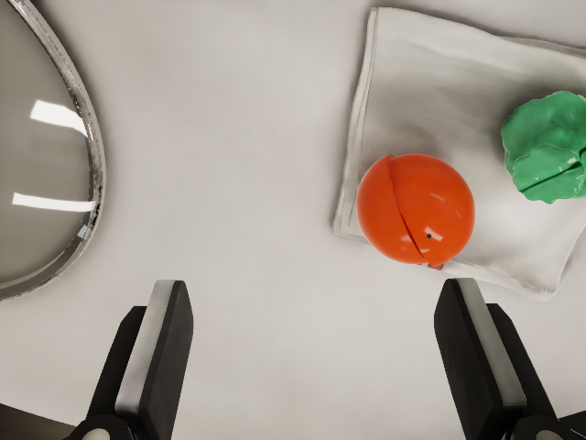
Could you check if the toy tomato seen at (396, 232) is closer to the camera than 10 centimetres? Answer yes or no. No
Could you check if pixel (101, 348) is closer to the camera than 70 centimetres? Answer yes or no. Yes
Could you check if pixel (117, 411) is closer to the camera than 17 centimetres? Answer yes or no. Yes
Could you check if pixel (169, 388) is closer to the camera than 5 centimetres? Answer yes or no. No
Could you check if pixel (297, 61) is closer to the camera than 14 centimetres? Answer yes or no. No
